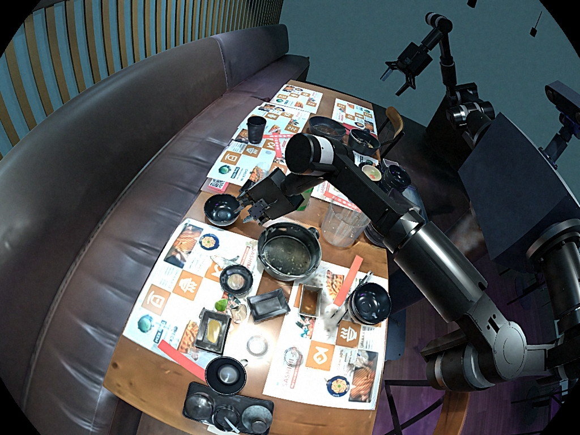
The real-world distance between the black bowl at (372, 302) and the spot at (153, 65) is approximately 159.5 cm.
The range from the camera to the black pot at (290, 259) is 65.2 cm.
distance from the black pot at (290, 259) to the chair at (398, 119) is roughly 127.5 cm
Depth-wise, of the black bowl at (372, 302) and the chair at (398, 119), the nearer is the black bowl.
A straight line from the spot at (66, 214) to the spot at (323, 316) would be 109.6 cm long.
The picture puts the spot at (153, 65) at a depth of 97.0 cm.
